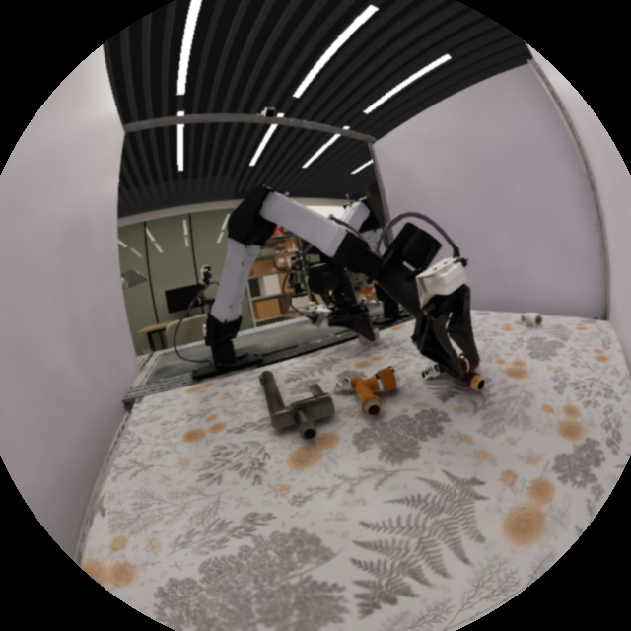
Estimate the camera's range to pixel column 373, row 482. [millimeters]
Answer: 188 mm.
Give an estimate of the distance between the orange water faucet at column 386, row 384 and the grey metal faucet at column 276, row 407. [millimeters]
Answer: I'd say 171 mm.
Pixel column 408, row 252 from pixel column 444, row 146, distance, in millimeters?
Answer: Roughly 848 mm.
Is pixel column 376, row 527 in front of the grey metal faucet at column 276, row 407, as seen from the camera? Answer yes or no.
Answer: yes
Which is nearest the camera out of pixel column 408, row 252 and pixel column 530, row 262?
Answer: The nearer one is pixel column 408, row 252.
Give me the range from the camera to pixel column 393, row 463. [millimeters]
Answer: It's 207 mm away.
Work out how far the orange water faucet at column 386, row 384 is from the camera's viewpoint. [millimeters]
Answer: I'd say 347 mm.
